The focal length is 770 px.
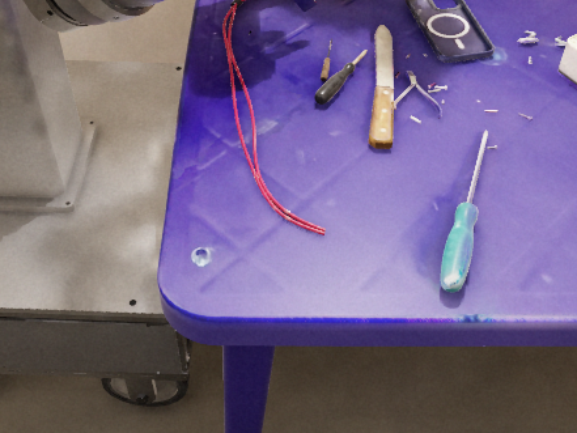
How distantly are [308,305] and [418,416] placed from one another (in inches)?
27.43

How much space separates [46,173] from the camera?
1.054 meters

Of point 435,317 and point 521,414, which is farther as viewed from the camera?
point 521,414

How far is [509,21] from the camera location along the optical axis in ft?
3.459

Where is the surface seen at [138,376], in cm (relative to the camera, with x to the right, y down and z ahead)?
(-21.7, 23.0, 110.8)

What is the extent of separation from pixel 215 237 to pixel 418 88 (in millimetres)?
336

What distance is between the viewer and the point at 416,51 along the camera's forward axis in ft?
3.301

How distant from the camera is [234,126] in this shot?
0.905m

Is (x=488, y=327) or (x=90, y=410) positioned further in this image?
(x=90, y=410)

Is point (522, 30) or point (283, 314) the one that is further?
point (522, 30)

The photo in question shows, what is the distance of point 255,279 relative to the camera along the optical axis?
76.1 centimetres

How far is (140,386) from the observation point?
49.02 inches

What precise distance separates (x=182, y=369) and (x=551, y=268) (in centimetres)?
54.3

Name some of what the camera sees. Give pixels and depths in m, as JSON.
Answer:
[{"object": "green handled screwdriver", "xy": [454, 258], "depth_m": 0.749}, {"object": "clear phone case", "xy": [458, 24], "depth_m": 1.043}, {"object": "wooden handled knife", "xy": [386, 88], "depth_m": 0.936}, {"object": "black handled screwdriver", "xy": [338, 79], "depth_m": 0.940}]

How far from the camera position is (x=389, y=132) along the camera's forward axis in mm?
884

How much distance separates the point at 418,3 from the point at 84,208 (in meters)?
0.556

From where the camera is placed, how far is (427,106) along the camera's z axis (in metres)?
0.935

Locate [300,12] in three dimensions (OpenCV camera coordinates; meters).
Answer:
(0.016, -0.284, 1.060)
